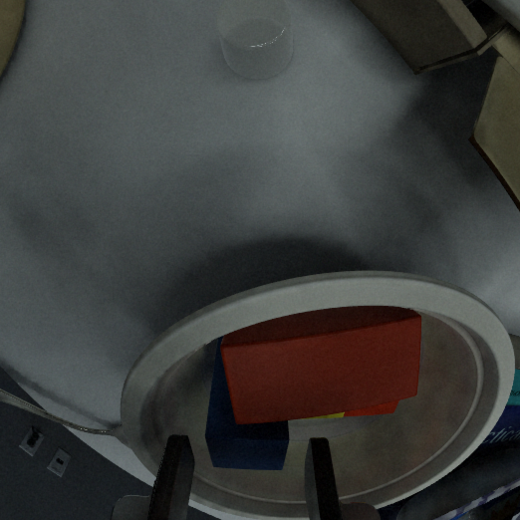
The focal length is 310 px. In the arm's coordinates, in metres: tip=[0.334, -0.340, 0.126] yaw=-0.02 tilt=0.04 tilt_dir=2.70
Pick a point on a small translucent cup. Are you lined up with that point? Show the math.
Small translucent cup: at (265, 48)
Spot straight below the gripper: (255, 360)
Error right in the image ≈ 0.005 m
Error up in the image ≈ 0.130 m
Image right, in the arm's axes = (cos(yaw), sin(yaw)) = (cos(-0.02), sin(-0.02)) = (1.000, -0.020)
Image up, in the arm's axes = (-sin(yaw), cos(yaw)) = (0.020, 1.000)
Move = error right × image right + error up × image up = 0.005 × (1.000, -0.020) + 0.130 × (0.020, 1.000) = (0.008, 0.130) m
Target = tip + move = (0.334, -0.340) + (0.008, 0.130) = (0.342, -0.210) m
Length of the move = √(0.008² + 0.130²) = 0.130 m
Lined up (within 0.02 m)? 0.130 ≥ 0.02, so no
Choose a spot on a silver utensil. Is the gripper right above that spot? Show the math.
Silver utensil: at (118, 432)
Spot straight below the gripper: (255, 360)
Error right in the image ≈ -0.101 m
Error up in the image ≈ -0.088 m
Image right, in the arm's axes = (cos(yaw), sin(yaw)) = (cos(-0.02), sin(-0.02)) = (1.000, -0.020)
Image up, in the arm's axes = (-sin(yaw), cos(yaw)) = (0.020, 1.000)
Move = error right × image right + error up × image up = -0.101 × (1.000, -0.020) + (-0.088) × (0.020, 1.000) = (-0.103, -0.086) m
Target = tip + move = (0.334, -0.340) + (-0.103, -0.086) = (0.231, -0.426) m
Length of the move = √((-0.103)² + (-0.086)²) = 0.134 m
Lined up (within 0.02 m)? 0.134 ≥ 0.02, so no
